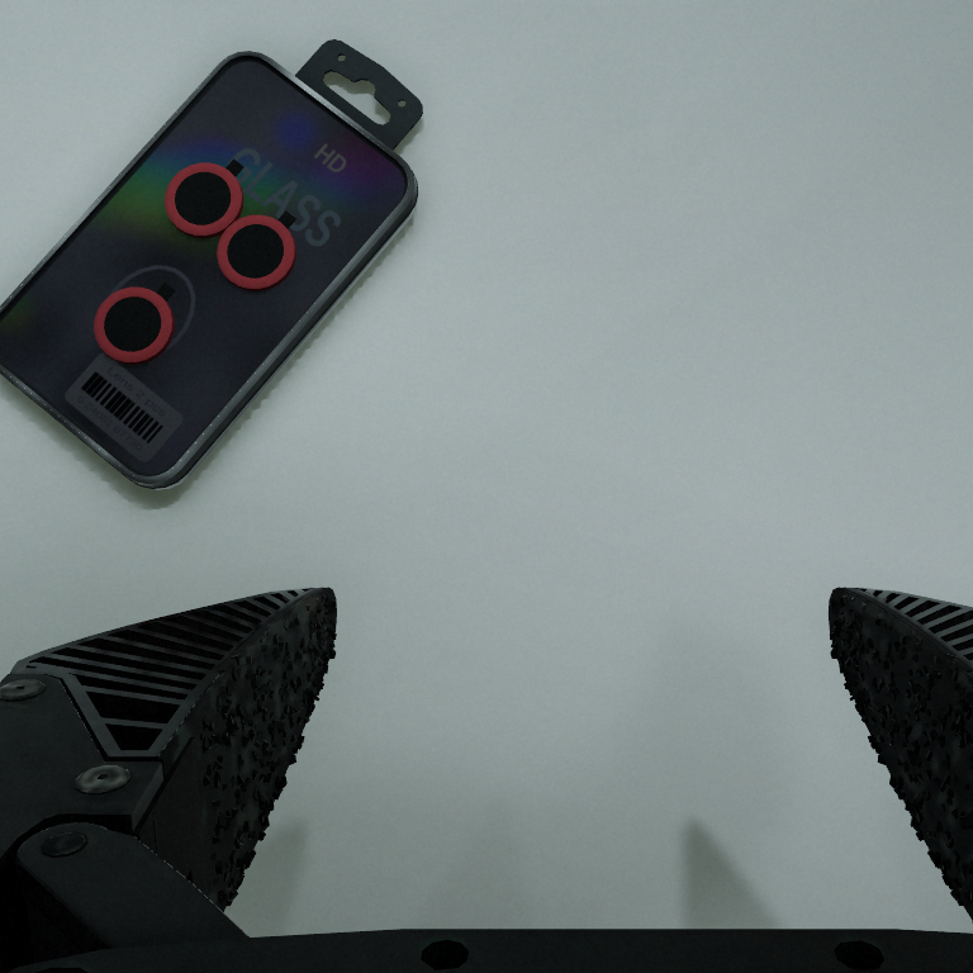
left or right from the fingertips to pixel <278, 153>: Left.
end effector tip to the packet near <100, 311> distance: 12.9cm.
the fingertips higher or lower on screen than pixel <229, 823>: Higher.
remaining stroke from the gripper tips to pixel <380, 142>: 8.8cm.
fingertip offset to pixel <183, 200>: Left by 8.5cm, up by 6.1cm, forward by 8.2cm.
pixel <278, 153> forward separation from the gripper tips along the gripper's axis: 8.8cm.
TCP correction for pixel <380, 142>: Left by 4.2cm, up by 7.3cm.
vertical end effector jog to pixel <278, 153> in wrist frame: Up by 7.1cm.
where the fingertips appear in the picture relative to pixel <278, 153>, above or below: Below.
